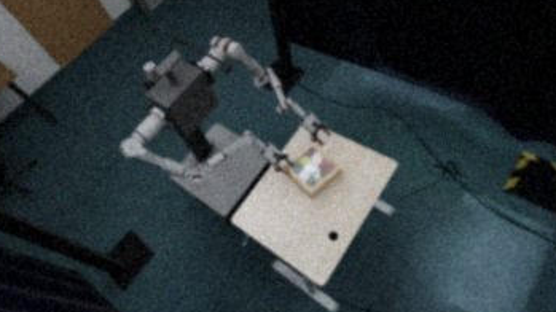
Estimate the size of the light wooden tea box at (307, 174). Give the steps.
Actual span ≈ 24.4 cm
Edges: (297, 186), (327, 155)
Span in the image = √((327 - 297)² + (186 - 155)²) = 43 px
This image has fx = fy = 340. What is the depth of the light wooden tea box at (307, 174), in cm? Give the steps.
Depth = focal length × actual span / span in the image = 340 × 24.4 / 43 = 192.9 cm
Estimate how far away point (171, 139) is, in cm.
325.6
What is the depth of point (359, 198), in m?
1.85
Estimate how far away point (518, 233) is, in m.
2.16
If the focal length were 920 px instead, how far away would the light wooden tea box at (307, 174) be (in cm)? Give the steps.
Depth = focal length × actual span / span in the image = 920 × 24.4 / 43 = 522.0 cm
